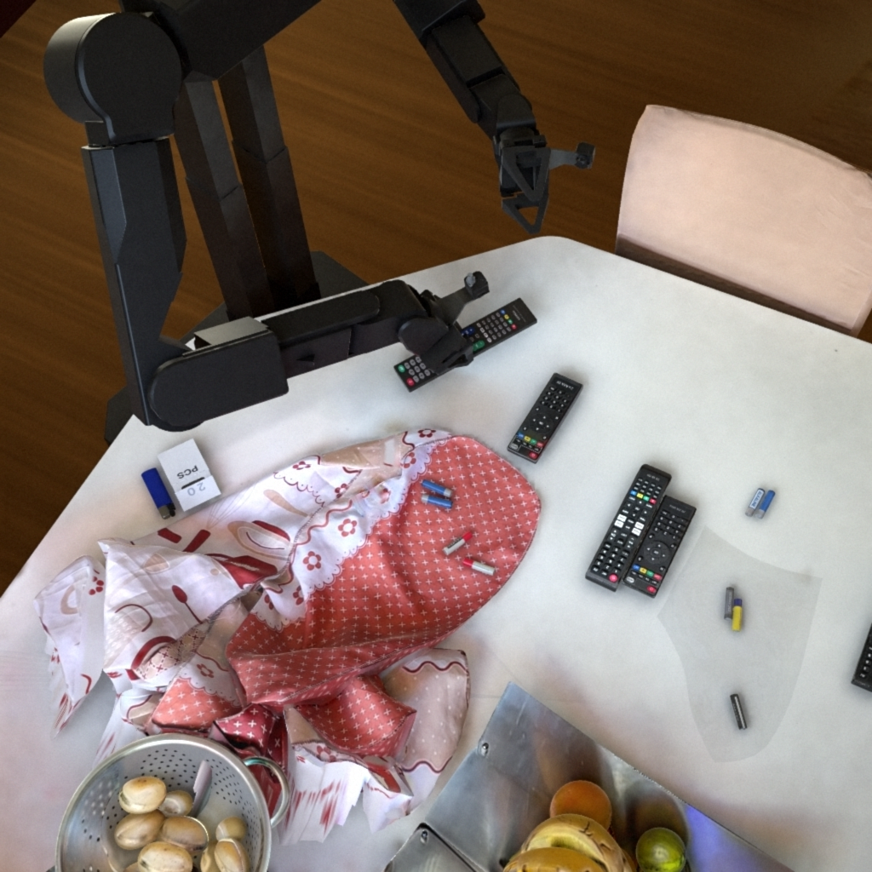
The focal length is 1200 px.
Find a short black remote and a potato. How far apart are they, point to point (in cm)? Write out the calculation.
Short black remote: pixel (552, 403), depth ≈ 168.8 cm
Potato: pixel (134, 825), depth ≈ 135.2 cm
Offset in the image plane ≈ 69.6 cm
Depth offset = 168.8 − 135.2 = 33.6 cm
Straight-line distance = √(offset in the image plane² + depth offset²) = √(69.6² + 33.6²) = 77.3 cm
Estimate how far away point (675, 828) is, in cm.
138.7
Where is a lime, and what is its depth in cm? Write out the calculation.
Location: (655, 858)
Opposite edges: (636, 849), (685, 849)
Size in pixels = 685 − 636 = 49 px
Physical size ≈ 5.4 cm
Distance from the camera = focal length × physical size / size in pixels = 1200 × 5.4 / 49 = 132.2 cm
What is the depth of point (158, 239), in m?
1.37
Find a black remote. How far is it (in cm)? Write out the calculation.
Location: (619, 535)
Opposite edges: (613, 519), (643, 534)
Size in pixels = √((643 − 613)² + (534 − 519)²) = 34 px
Physical size ≈ 4.4 cm
Distance from the camera = focal length × physical size / size in pixels = 1200 × 4.4 / 34 = 155.3 cm
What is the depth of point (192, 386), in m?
1.41
